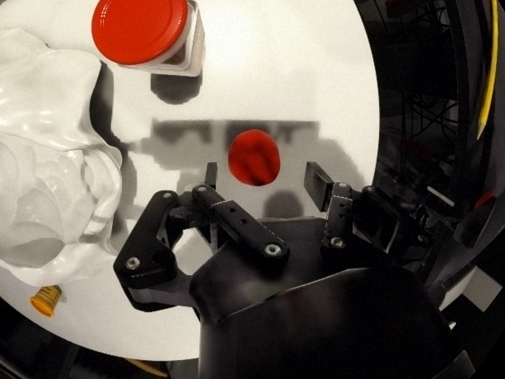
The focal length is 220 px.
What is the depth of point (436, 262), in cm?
17.2
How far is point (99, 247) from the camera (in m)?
0.162
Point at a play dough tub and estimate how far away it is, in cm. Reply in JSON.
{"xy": [44, 294], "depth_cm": 25.2}
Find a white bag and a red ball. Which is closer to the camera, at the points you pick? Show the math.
White bag: pixel (24, 215), depth ≈ 21.6 cm
Red ball: pixel (250, 156), depth ≈ 16.2 cm
Depths: 16.2 < 21.6
Closer: red ball
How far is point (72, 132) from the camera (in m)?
0.138
